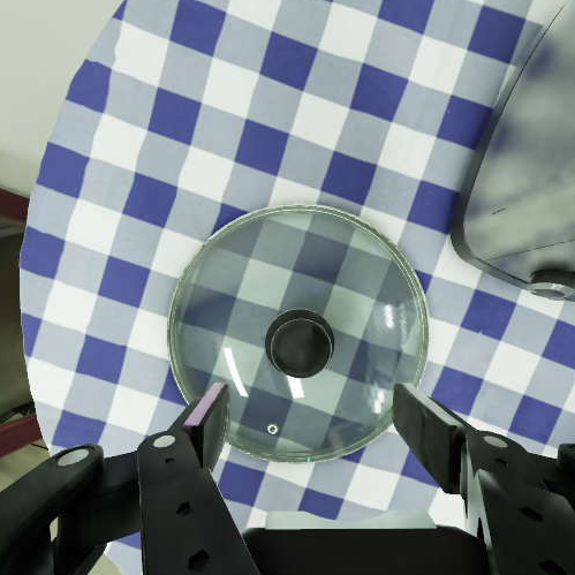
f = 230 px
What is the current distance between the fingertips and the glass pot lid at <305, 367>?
5.5 centimeters
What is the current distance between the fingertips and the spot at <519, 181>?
19.7 centimeters
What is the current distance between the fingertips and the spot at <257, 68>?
28.1 centimeters
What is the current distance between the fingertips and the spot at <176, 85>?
28.8 centimeters
